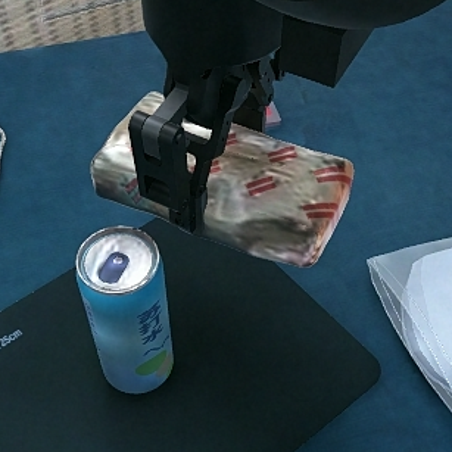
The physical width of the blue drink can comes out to 5.4 centimeters.
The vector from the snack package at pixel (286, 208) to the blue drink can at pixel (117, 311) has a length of 13.0 centimeters.
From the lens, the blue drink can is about 45.2 centimeters away.
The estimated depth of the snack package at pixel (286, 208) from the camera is 40.0 centimeters.
